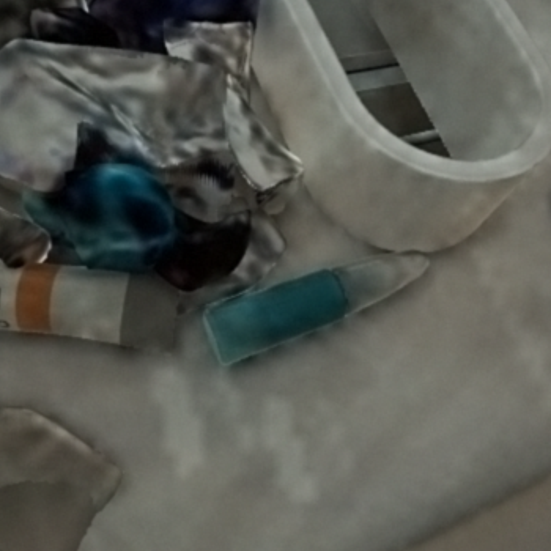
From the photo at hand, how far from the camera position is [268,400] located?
245 mm

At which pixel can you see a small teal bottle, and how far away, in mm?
(296,309), 237 mm

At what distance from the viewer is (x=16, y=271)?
22.6 cm

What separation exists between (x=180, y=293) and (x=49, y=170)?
0.074 m

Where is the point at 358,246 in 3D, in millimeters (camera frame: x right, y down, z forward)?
(45, -16, 285)

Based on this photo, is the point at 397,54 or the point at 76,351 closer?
the point at 76,351

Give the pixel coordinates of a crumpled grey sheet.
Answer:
(134, 99)

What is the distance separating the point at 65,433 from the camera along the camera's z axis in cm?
22.3

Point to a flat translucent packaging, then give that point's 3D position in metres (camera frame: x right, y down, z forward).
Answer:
[43,498], at (-0.093, 0.090, 0.218)

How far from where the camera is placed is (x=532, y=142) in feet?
0.783

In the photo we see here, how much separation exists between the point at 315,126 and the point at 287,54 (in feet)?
0.136

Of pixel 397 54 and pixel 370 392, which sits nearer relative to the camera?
pixel 370 392

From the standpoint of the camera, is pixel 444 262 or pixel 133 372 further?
pixel 444 262

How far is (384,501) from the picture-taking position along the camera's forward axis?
23.2 centimetres

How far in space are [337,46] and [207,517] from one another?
33.8 cm

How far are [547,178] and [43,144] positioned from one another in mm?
282

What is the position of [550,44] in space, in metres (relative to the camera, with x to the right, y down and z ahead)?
(0.199, -0.167, 0.374)

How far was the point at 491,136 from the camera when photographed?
0.297 metres

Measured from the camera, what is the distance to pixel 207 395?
0.243 m

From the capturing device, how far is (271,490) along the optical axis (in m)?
0.229
